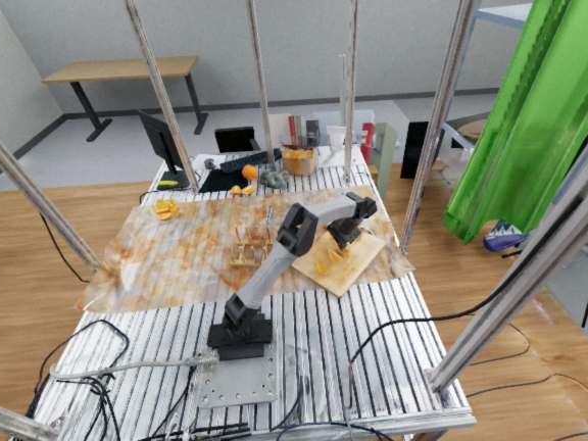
the wooden rack located at (244,262)/the black keyboard located at (254,161) farther from lens:
the black keyboard
range the cardboard box located at (301,161) to the wooden rack located at (244,262):
0.67 m
front-most of the spot at (271,306), the cardboard box located at (301,161):
the spot at (271,306)
the spot at (437,184)/the spot at (219,166) closer to camera:
the spot at (219,166)
distance from camera to the spot at (451,226):
2.02 m
the spot at (70,385) distance from lens:
0.90 m
lens-to-spot at (582,349) distance:
1.54 m
